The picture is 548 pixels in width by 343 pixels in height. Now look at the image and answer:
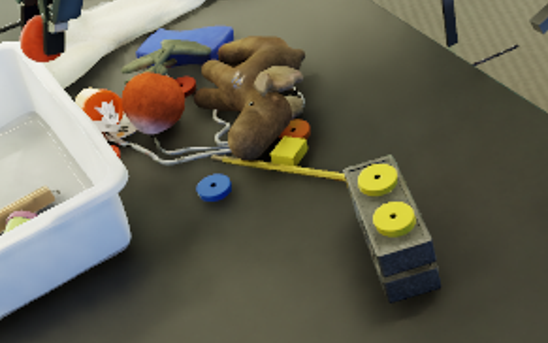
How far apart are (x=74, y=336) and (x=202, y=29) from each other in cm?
49.2

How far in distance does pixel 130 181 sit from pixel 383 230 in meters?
0.351

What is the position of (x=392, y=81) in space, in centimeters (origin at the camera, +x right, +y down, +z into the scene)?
(13.4, -10.1, 114.0)

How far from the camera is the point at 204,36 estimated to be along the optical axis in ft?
4.184

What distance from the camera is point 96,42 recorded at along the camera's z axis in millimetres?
1294

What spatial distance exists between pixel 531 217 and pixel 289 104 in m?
0.301

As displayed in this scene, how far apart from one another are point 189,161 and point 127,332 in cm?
24.2

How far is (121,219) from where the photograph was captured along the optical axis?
992 millimetres

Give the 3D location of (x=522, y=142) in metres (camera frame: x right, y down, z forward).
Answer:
(0.248, -0.029, 1.010)

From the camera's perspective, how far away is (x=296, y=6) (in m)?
1.318

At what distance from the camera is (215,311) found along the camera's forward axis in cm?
92.9

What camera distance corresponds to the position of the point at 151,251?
1.013 meters

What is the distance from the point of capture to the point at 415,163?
1.024m

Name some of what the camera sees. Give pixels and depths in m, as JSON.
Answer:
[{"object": "brown plush toy", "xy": [260, 106], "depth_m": 1.075}]

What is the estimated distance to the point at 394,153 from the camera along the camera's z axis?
1042 millimetres
